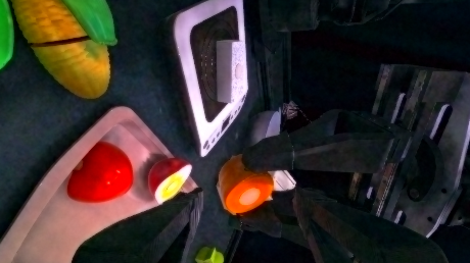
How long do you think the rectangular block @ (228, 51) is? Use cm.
Maybe 7 cm.

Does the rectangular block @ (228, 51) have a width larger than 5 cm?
no

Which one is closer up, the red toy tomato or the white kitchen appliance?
The red toy tomato, by the look of it.

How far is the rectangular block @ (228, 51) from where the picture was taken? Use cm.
Looks like 27 cm.

